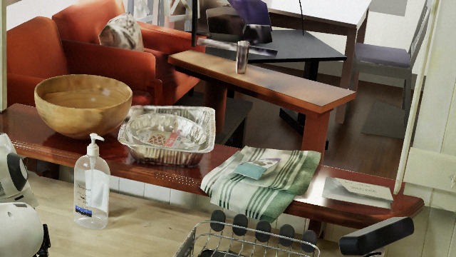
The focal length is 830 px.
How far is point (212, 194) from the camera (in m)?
2.21
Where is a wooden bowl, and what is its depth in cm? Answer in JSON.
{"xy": [88, 106], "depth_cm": 253.0}
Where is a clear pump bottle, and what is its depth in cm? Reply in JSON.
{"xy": [88, 208], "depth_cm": 221.7}
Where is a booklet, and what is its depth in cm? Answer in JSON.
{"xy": [347, 191], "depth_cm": 224.3}
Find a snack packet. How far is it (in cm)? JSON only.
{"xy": [253, 170], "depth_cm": 220.9}
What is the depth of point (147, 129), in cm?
244.8
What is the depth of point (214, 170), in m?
2.27
